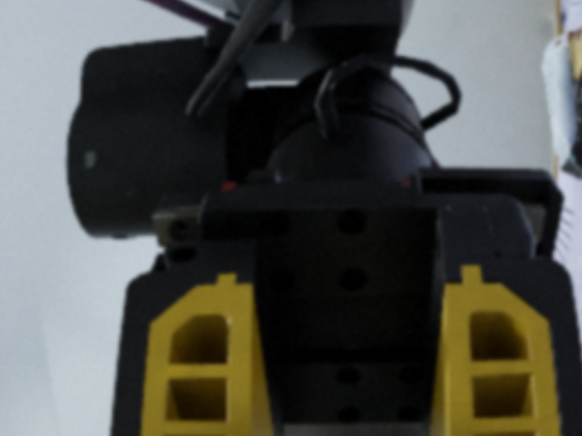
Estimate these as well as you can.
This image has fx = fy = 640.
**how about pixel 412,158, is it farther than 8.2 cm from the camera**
yes

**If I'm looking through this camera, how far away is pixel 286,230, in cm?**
13.9

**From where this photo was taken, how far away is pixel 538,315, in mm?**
110

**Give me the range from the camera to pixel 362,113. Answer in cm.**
20.3

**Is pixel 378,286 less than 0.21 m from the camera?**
yes

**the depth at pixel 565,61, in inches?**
17.9

